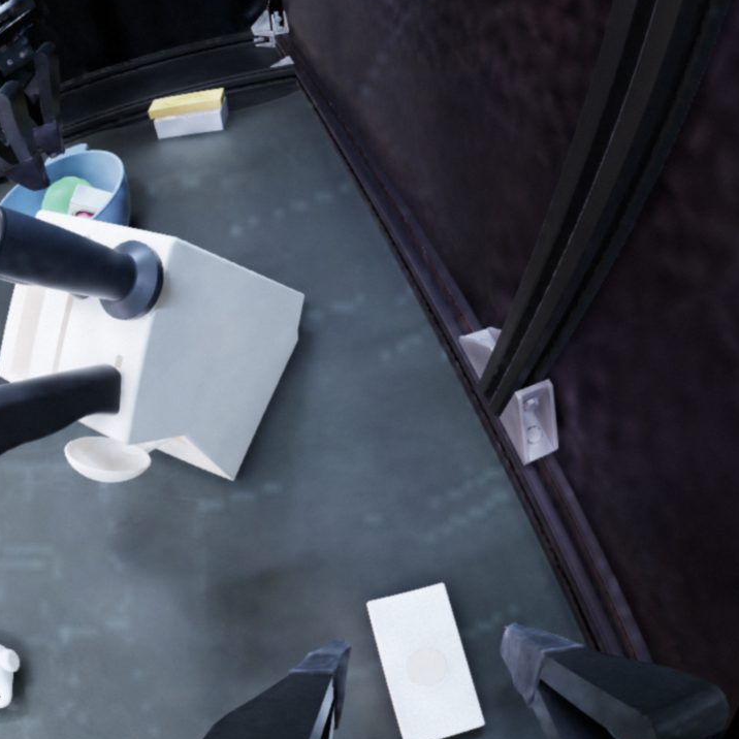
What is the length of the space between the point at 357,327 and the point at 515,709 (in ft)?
0.736

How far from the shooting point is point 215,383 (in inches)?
6.78

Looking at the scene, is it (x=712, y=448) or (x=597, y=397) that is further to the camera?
(x=597, y=397)

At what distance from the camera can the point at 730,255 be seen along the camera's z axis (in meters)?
0.093

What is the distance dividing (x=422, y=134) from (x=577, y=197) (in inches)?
6.32

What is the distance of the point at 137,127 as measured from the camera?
394mm

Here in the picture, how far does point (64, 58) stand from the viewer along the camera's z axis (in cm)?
44.3

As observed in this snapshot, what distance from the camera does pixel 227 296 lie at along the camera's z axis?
164mm

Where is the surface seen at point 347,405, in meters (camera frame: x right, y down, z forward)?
(-0.012, 0.019, 0.245)

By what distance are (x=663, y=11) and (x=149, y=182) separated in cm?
39.3

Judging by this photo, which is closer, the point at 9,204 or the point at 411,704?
the point at 411,704

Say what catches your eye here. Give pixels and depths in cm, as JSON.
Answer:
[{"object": "yellow block", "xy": [198, 110], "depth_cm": 36.8}, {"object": "toy knife", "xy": [51, 399], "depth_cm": 9.2}, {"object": "toy sharpening steel", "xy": [132, 278], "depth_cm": 11.1}]

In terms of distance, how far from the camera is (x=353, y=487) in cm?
22.2

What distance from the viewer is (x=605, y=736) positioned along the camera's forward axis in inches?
3.39

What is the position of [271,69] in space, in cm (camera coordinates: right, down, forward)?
(-11.0, -33.1, 42.5)

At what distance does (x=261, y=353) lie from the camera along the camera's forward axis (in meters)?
0.212

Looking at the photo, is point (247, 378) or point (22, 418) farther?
point (247, 378)

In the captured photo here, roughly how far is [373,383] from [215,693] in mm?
181
